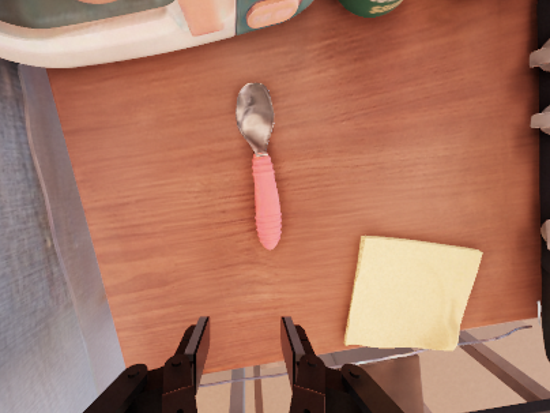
[request] In this picture, how far from the camera is the spoon? Answer in a sentence.
[reply] It's about 6.7 inches away.
[request] Tell me if the yellow folded cloth would slide into a 2 inches opening without touching the sides.
[reply] No
[request] Tell me how far into the scene the yellow folded cloth sits, measured from the camera. Tell me briefly.
[reply] 7.4 inches.
